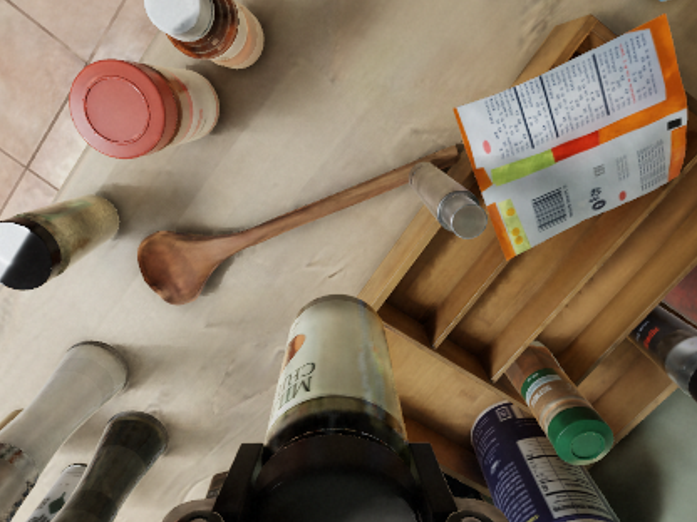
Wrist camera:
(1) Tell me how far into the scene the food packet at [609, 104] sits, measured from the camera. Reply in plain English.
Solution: Close to 29.1 centimetres.
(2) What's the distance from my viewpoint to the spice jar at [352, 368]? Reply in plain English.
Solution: 15.7 centimetres or so.
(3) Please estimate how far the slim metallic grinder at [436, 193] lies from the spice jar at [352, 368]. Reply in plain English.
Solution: Somewhere around 15.1 centimetres.
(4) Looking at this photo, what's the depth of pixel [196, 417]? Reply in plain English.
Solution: Its depth is about 46.9 centimetres.
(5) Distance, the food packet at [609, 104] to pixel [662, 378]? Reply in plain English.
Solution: They're about 26.0 centimetres apart.
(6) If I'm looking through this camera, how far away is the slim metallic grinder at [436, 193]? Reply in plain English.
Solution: It's about 27.4 centimetres away.
